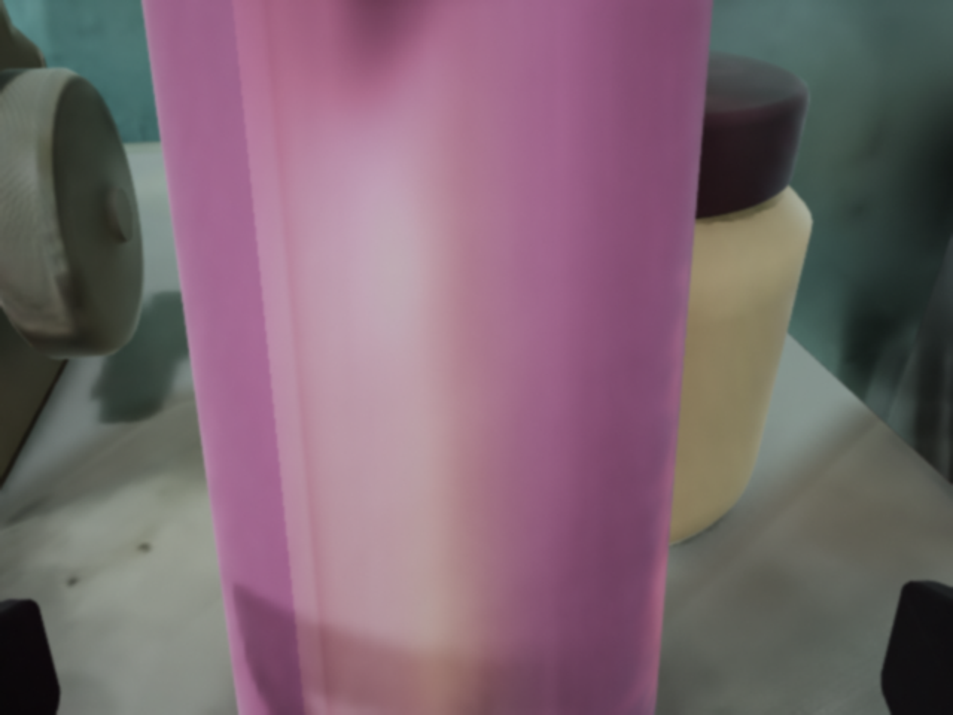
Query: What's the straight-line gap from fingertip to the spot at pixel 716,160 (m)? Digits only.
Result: 0.095
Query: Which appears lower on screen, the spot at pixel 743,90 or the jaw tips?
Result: the jaw tips
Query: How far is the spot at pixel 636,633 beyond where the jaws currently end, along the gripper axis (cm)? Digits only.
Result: 1.3
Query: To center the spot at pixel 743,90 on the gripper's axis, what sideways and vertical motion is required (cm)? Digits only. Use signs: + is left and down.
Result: (-5.2, -5.3)
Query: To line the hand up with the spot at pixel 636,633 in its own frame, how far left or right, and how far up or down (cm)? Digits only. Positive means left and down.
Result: (-2.2, 1.1)
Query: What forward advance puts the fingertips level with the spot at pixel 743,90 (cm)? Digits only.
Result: 9.0
